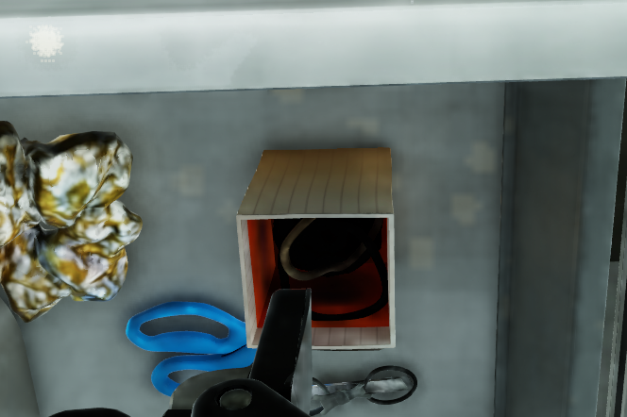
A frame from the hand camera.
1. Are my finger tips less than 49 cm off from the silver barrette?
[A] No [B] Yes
B
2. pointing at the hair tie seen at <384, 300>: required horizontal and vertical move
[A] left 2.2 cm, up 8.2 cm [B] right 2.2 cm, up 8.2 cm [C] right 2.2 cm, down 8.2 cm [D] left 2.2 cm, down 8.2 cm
D
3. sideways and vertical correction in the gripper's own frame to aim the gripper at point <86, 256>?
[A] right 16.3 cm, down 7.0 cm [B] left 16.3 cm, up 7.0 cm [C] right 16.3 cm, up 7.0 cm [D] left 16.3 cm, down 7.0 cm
D
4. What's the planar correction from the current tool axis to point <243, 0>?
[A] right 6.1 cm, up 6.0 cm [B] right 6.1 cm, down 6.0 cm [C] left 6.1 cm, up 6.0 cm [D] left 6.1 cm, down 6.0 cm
C
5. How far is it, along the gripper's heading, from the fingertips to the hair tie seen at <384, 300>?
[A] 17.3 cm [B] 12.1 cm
A
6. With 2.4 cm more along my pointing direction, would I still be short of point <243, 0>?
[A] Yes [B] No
A
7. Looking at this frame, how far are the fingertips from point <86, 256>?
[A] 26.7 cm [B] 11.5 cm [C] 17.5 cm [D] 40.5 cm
A
